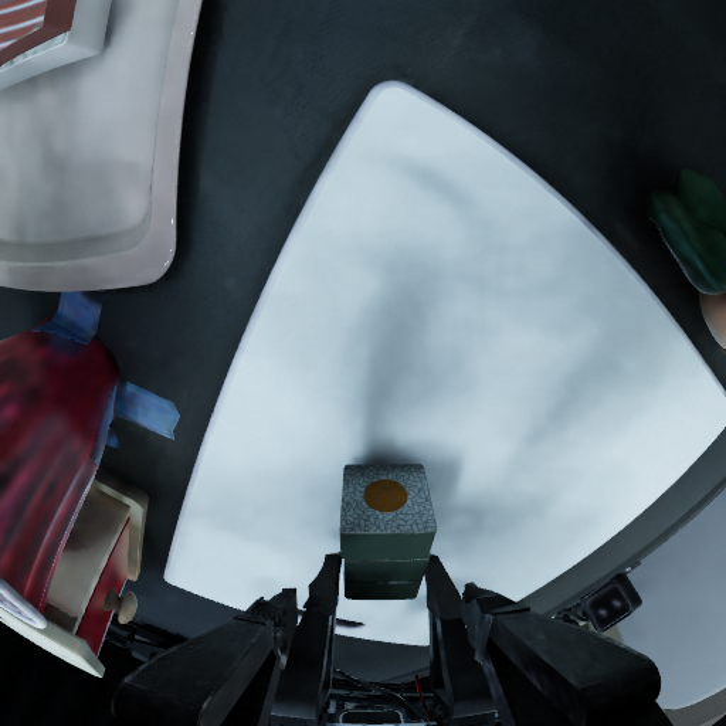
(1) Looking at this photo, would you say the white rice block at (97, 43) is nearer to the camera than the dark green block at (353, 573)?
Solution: Yes.
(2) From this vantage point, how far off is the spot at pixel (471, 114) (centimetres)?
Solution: I'd say 9.6 cm.
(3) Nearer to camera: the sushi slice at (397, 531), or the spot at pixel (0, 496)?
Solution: Should be the spot at pixel (0, 496).
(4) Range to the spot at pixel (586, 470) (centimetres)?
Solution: Around 16.6 cm.
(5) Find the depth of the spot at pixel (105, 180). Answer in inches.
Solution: 3.9 in or so.
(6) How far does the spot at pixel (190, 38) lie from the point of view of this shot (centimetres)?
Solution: Approximately 7.2 cm.
